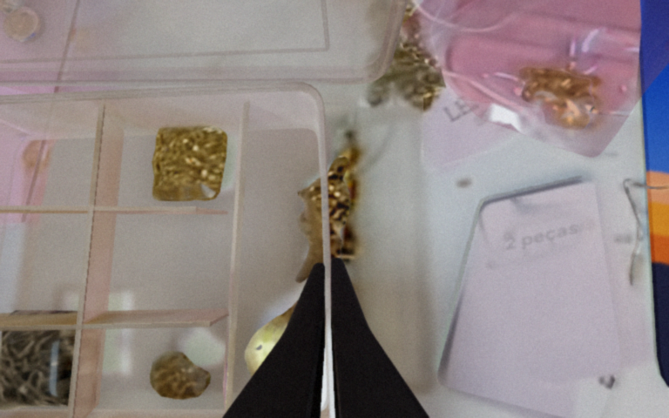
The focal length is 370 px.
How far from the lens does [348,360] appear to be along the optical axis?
0.235 ft

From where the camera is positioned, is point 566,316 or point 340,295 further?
point 566,316

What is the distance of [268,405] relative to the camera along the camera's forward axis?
0.065m

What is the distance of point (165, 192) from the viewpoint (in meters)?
0.144

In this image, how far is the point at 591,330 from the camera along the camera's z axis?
14.3cm

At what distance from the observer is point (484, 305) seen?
145 millimetres

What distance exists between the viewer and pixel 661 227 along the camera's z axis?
0.485 ft

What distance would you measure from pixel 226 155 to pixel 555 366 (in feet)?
0.499

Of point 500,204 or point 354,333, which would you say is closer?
point 354,333

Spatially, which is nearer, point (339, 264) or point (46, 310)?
point (339, 264)

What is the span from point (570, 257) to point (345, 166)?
9.7 centimetres

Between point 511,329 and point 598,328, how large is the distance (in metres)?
0.034

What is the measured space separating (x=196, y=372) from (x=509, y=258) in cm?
12.9

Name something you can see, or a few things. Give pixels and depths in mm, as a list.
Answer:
- paper card (500, 342): 143 mm

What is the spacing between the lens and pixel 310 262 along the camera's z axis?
14.2cm

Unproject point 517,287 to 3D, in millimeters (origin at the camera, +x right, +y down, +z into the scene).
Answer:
(73, 31, 146)

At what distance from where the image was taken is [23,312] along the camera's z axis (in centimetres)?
13.9

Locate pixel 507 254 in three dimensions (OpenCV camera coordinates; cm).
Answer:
(7.0, 1.8, 14.8)
